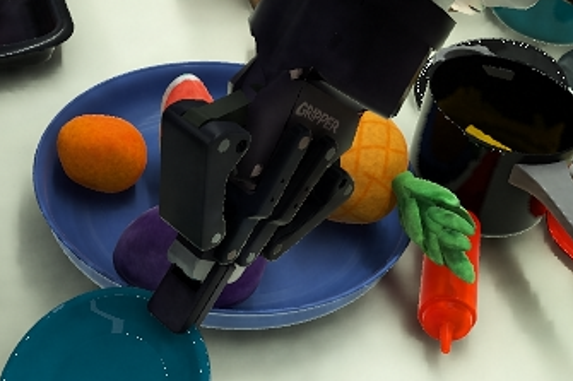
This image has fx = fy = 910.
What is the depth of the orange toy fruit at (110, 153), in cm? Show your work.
True size: about 5.6 cm
Opposite edges: (58, 153), (146, 153)
Apparent size = 146 - 58 = 88 px
Distance from the camera = focal length * true size / apparent size = 910 * 5.6 / 88 = 57.9 cm
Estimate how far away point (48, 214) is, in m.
0.539
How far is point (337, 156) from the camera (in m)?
0.413
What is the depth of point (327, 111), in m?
0.384
